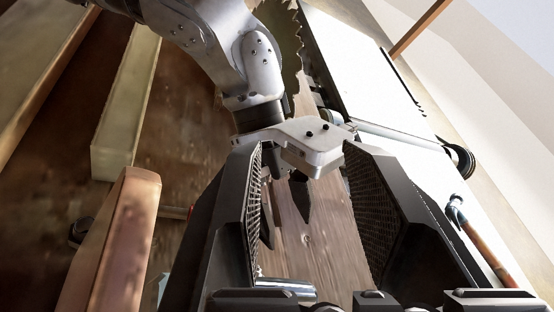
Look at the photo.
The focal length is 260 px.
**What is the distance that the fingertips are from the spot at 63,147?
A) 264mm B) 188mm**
A)

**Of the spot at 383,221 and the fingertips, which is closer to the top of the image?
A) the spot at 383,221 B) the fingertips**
B)

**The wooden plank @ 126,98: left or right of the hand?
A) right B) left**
B)

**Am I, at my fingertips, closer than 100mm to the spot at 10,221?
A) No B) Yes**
A)

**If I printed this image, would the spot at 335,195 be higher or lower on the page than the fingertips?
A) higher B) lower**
B)

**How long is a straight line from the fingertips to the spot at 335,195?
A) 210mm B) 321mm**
B)

